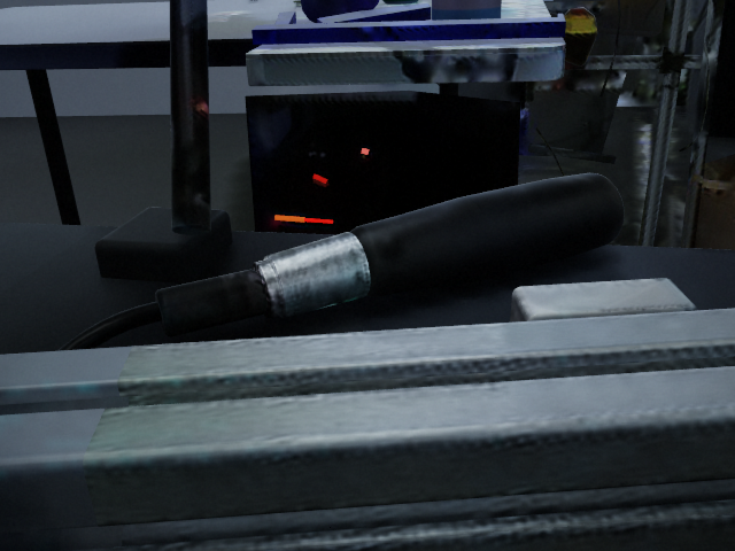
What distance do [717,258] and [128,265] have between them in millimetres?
256

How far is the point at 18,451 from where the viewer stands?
0.125m

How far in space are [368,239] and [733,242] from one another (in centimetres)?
153.0

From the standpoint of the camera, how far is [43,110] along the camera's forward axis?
55.32 inches

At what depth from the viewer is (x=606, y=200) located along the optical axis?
30.0cm

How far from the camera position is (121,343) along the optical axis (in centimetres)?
26.5

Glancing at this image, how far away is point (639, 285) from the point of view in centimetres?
23.0

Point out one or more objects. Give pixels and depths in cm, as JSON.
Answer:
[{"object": "black cylindrical handle", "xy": [547, 207], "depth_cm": 28.9}]

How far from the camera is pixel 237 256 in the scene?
0.335 meters

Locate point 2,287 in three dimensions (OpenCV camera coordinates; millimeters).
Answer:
(-158, 5, 314)

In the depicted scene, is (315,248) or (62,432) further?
(315,248)

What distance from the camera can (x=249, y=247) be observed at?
344 mm

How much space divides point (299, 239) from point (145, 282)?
0.252 ft

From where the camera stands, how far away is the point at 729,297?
0.278m

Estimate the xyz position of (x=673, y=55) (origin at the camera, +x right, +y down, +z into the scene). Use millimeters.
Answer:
(675, -485, 1582)

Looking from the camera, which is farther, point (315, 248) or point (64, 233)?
point (64, 233)

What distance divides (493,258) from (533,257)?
2.1cm

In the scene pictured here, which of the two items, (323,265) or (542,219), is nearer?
(323,265)
